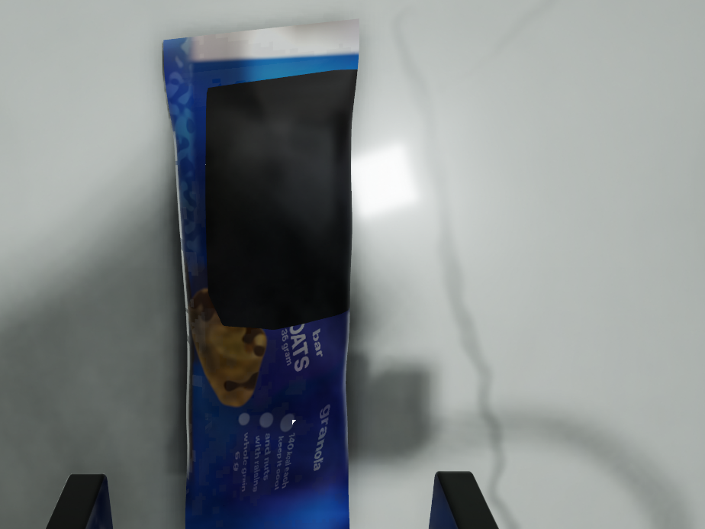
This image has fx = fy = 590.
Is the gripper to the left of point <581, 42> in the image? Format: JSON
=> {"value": true}
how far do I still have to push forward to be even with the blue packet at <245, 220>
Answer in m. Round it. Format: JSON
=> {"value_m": 0.04}
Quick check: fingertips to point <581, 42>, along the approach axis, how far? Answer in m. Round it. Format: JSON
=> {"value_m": 0.06}
